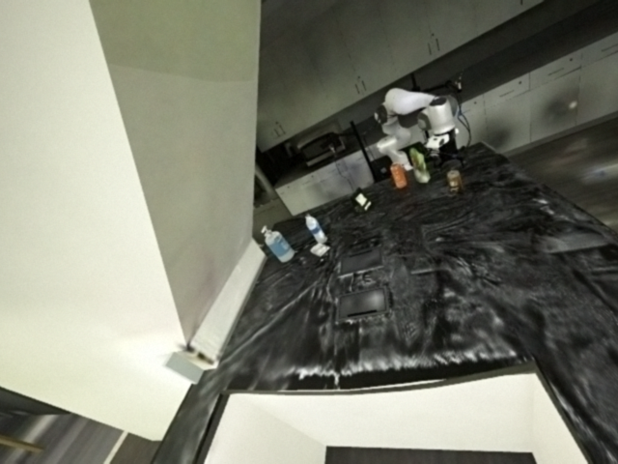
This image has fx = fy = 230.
The depth at the spot at x=356, y=202 is 1.42 meters.
The segment joining the green packet located at x=418, y=170 and the black packet located at x=361, y=207 has a length of 0.40 meters.
The distance of the large pump bottle located at x=280, y=248 from the spot at x=356, y=202 is about 0.55 meters.
The spot at x=436, y=144 appears at a camera distance of 0.99 meters.
Between the black packet located at x=361, y=207 and the spot at x=348, y=304, the one that comes first in depth is the spot at x=348, y=304.
The large pump bottle located at x=280, y=248 sits 1.42 meters from the camera.
Looking at the spot at x=398, y=110 and the spot at x=387, y=127, the one further back is the spot at x=387, y=127.
The camera's distance to the green packet located at x=418, y=170 comes out to 1.35 meters.
